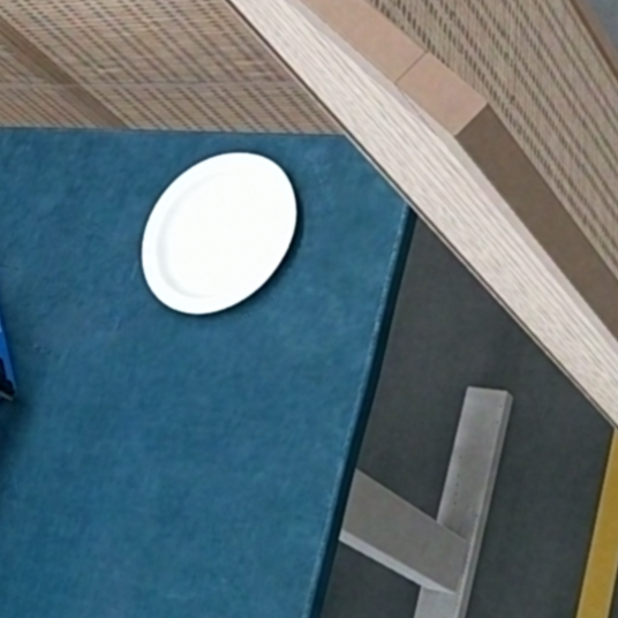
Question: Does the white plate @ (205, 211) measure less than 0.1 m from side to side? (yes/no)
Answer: no

